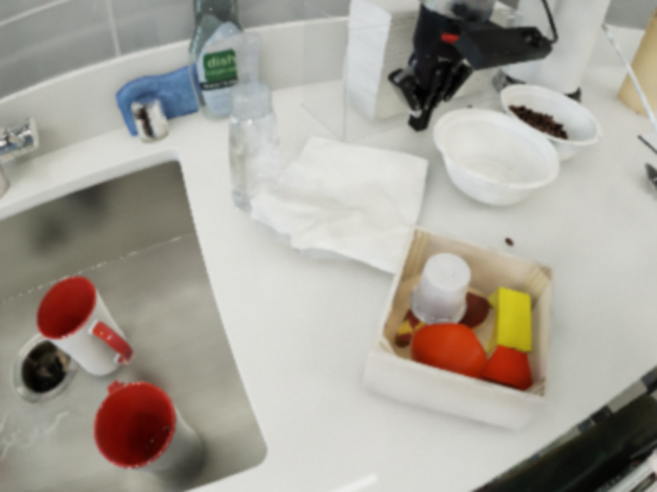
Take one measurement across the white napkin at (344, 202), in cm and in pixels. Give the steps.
Physical size ≈ 15.5 cm
Edge pixels: (275, 190), (418, 216)
Size in the image = √((418 − 275)² + (216 − 190)²) = 145 px
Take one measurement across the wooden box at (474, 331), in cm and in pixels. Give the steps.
Physical size ≈ 13.3 cm
Edge pixels: (384, 306), (552, 353)
Size in the image = √((552 − 384)² + (353 − 306)²) = 174 px
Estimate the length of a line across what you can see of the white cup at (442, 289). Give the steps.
Physical size ≈ 4.4 cm
Edge pixels: (415, 286), (466, 292)
Size in the image = √((466 − 415)² + (292 − 286)²) = 51 px
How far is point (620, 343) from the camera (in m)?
0.400
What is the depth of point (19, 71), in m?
0.380
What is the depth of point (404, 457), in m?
0.312
